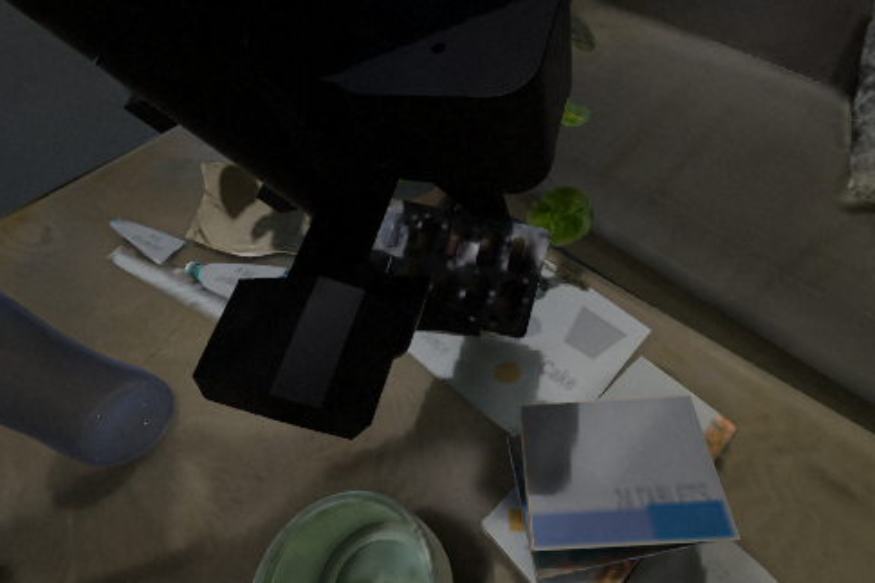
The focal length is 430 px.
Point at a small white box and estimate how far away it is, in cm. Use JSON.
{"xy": [668, 493], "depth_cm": 21.9}
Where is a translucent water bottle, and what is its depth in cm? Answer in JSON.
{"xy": [8, 356], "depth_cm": 25.2}
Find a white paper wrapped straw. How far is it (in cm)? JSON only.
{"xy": [139, 262], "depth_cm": 47.2}
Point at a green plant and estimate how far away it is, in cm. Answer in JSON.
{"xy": [571, 219], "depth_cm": 36.7}
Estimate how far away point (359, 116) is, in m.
0.10
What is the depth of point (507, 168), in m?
0.10
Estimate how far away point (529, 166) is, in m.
0.10
